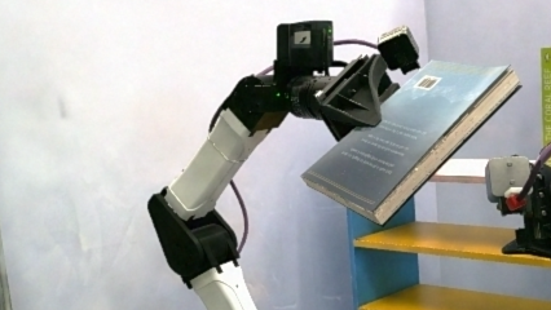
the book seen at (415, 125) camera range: 33.9 inches
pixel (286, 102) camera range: 42.5 inches
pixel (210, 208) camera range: 47.7 inches
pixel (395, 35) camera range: 39.6 inches
